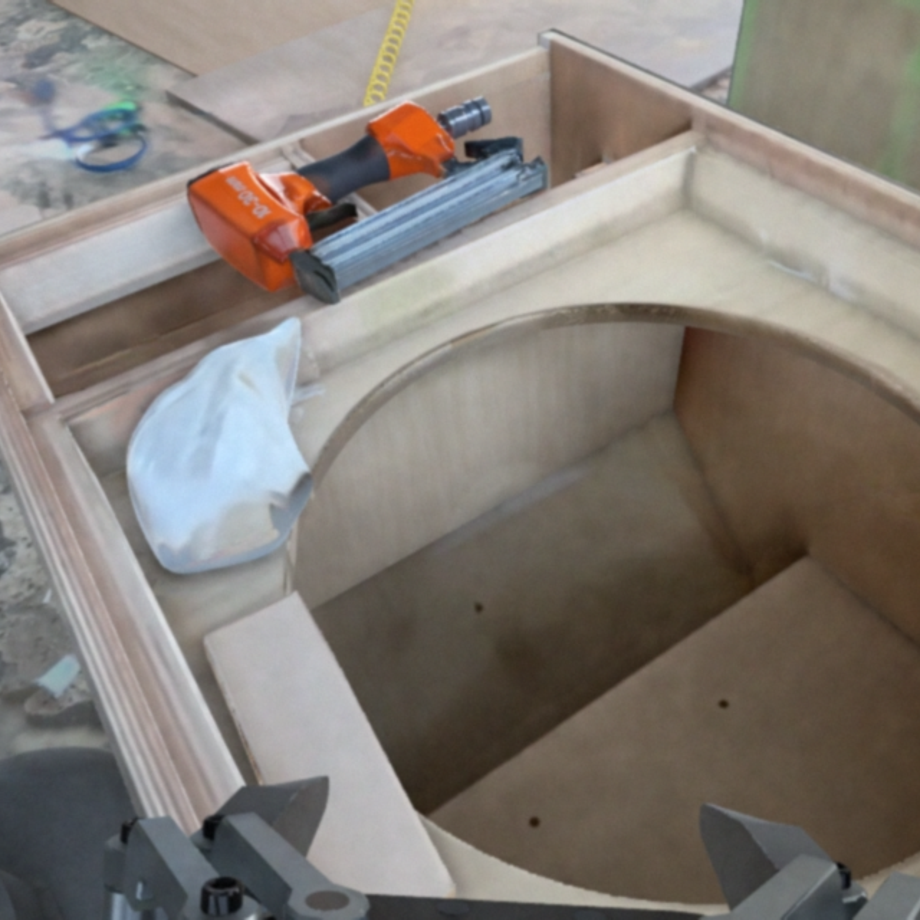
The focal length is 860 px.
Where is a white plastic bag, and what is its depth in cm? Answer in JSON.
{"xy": [196, 440], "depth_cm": 49.9}
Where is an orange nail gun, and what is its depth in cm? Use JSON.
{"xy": [246, 232], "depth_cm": 58.9}
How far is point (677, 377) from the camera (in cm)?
88.1
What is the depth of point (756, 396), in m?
0.790
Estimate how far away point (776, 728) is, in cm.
71.5
